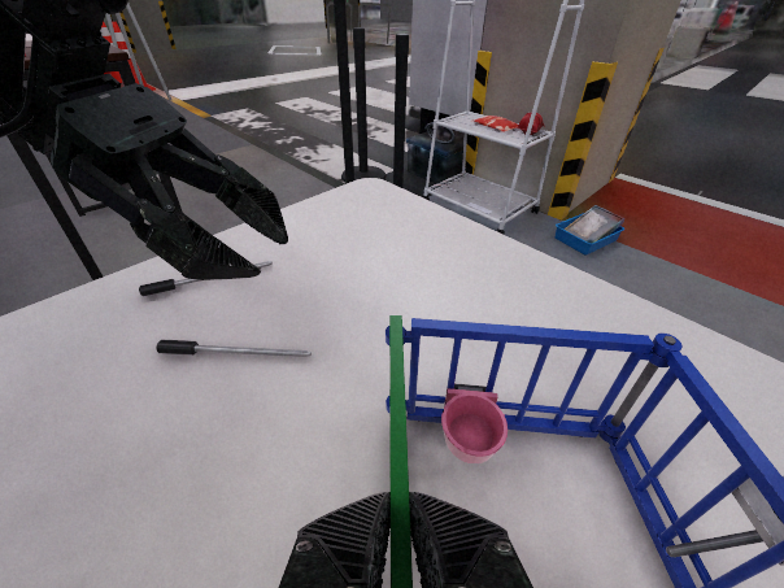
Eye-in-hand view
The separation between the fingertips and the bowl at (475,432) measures 12 centimetres.
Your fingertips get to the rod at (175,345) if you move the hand 20 centimetres to the left, 5 centimetres up and 18 centimetres forward.
